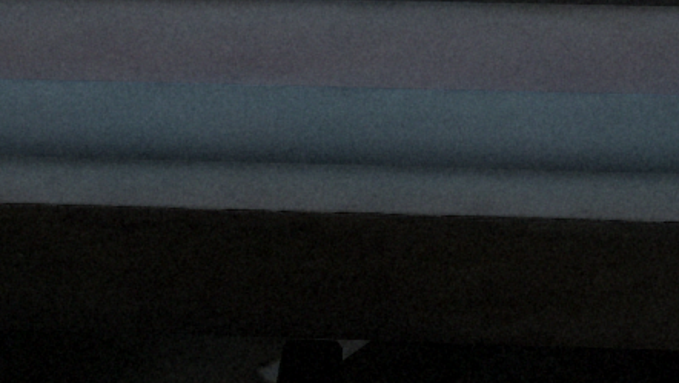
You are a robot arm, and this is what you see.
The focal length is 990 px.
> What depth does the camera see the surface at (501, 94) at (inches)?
about 6.1 inches
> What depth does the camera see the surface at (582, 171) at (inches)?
about 6.2 inches
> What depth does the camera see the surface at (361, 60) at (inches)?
about 7.0 inches
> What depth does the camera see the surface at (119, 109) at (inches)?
about 6.3 inches
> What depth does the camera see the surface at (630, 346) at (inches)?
about 5.6 inches
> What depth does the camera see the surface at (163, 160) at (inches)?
about 6.4 inches
